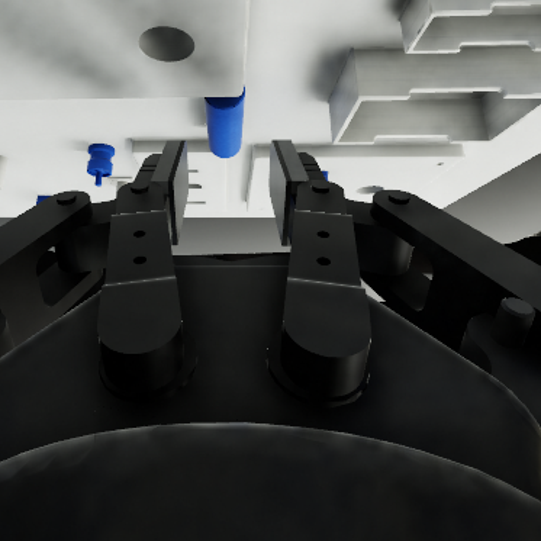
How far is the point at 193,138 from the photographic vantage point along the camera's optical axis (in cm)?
21.0

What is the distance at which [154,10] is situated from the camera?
0.100m

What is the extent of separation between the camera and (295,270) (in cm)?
7.7

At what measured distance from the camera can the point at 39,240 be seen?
3.49 inches

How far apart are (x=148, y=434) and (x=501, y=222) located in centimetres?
48.4

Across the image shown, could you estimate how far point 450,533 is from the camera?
0.094 feet

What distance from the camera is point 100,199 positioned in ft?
1.020

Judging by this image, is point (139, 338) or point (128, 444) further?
point (139, 338)

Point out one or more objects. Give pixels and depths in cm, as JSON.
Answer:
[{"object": "blue cylinder", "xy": [221, 142], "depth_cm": 18.0}]

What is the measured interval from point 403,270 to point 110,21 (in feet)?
0.341

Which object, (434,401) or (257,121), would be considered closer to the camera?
(434,401)

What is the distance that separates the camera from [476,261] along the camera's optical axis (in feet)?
0.302

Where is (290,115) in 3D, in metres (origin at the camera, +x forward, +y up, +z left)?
(0.192, 0.074, -0.008)

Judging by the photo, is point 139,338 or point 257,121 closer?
point 139,338

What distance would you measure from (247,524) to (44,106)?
196mm

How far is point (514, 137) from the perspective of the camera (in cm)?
23.0

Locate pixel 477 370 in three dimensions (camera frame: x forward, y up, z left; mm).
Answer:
(72, -13, -29)
